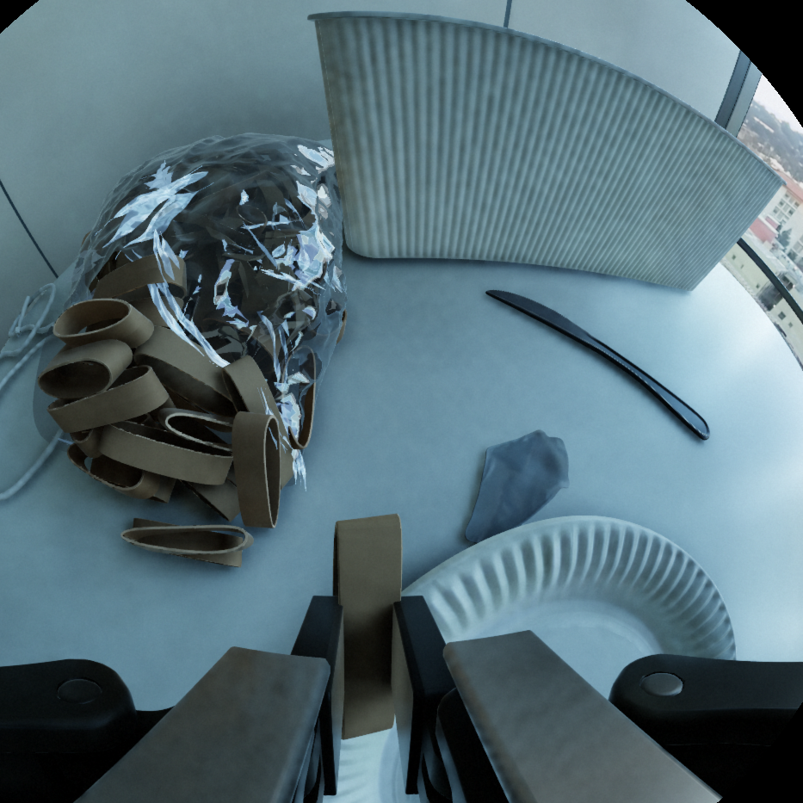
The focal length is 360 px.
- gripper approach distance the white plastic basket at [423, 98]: 3 cm
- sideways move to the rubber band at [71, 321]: 13 cm to the left
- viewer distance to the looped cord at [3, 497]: 14 cm
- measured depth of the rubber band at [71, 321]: 12 cm
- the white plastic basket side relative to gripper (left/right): right
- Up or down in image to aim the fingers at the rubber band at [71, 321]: up
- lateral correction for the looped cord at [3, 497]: left
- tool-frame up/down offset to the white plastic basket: 21 cm up
